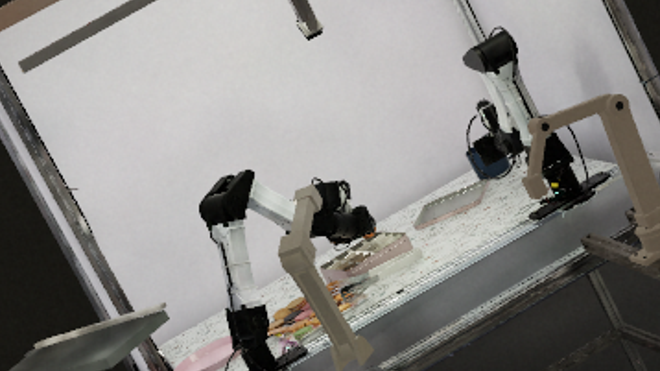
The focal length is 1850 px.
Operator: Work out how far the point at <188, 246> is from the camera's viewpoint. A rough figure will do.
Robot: Its depth is about 4.8 meters.
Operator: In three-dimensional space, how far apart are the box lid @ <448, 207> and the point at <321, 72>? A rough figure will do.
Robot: Estimated: 0.5 meters.
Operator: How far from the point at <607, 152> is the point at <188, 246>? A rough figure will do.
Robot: Somewhere around 1.1 meters.
